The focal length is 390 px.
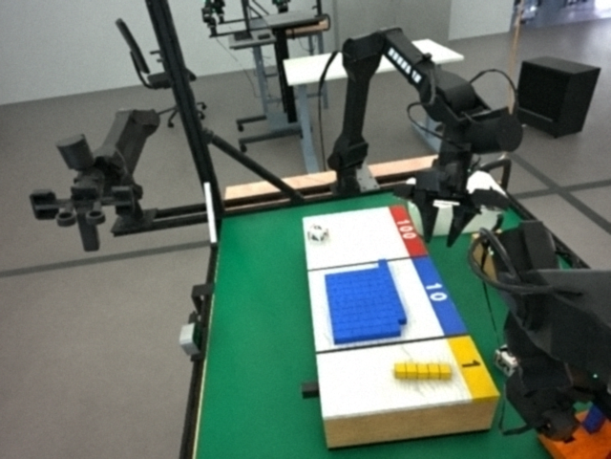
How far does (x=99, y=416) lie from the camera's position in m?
1.53

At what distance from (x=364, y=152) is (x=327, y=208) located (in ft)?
0.57

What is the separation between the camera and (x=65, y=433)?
1.49 meters

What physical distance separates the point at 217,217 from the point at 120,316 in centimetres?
123.5

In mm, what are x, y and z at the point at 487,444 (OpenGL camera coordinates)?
(243, -286, -520)

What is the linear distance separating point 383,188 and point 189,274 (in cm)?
145.0

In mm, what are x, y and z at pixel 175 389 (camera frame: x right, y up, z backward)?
(-531, -651, -1587)

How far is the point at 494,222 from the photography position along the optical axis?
86.8 cm

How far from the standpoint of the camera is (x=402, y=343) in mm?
557

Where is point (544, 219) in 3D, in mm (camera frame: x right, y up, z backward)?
(1358, 57, -2213)

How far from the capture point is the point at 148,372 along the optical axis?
65.77 inches

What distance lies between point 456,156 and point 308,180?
1.957 ft

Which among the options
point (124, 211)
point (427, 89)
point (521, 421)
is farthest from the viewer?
point (124, 211)

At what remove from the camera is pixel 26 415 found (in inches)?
61.75

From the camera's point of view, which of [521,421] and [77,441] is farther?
[77,441]

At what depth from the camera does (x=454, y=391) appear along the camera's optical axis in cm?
49.0

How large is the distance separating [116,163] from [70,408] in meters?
1.20

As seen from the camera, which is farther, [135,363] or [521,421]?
[135,363]

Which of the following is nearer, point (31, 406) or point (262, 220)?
point (262, 220)

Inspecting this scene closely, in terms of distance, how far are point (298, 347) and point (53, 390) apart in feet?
4.94

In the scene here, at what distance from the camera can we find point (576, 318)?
0.25 metres

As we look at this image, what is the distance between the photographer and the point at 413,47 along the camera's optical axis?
70.2 cm

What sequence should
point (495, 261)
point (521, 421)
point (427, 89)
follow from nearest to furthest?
point (495, 261), point (521, 421), point (427, 89)
